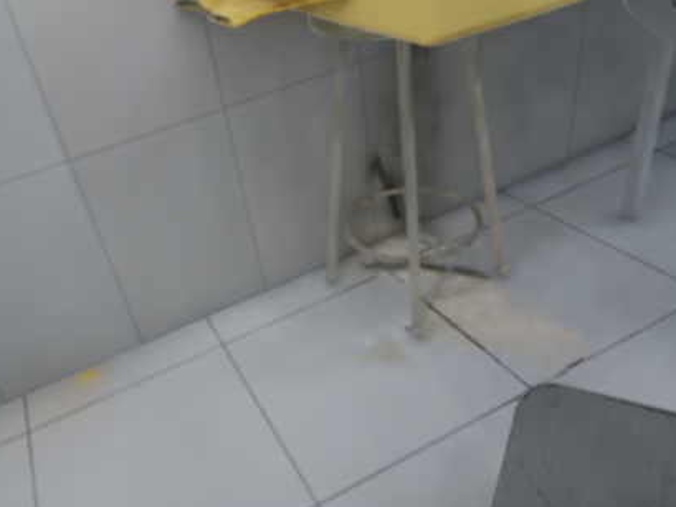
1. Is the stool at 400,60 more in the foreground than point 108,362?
Yep
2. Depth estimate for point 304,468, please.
Approximately 103.3 cm
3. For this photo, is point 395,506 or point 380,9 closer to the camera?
Point 380,9
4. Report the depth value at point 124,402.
Approximately 118.4 cm
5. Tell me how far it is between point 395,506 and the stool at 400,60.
Approximately 74.1 cm
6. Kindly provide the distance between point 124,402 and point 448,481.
Approximately 66.3 cm
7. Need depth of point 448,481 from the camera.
Approximately 100.0 cm
